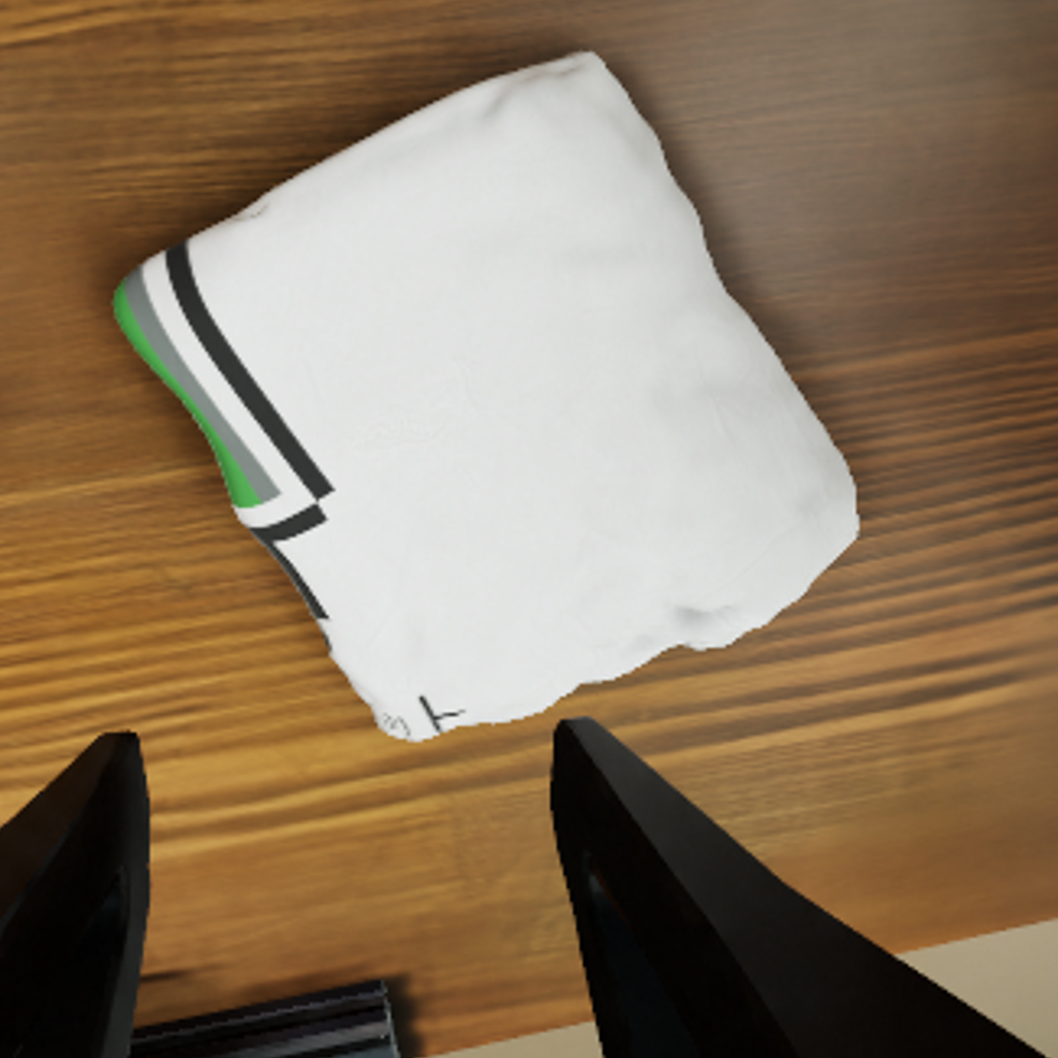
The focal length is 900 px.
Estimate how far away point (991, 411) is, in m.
0.299
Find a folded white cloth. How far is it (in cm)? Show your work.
Location: (538, 457)
Opposite edges: (341, 151), (641, 666)
Size in the image = √((641 − 341)² + (666 − 151)²) = 596 px
Physical size ≈ 17.4 cm
Depth = focal length × physical size ÷ size in the image = 900 × 17.4 ÷ 596 = 26.3 cm
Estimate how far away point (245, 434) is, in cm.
23.6
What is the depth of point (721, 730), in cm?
33.5
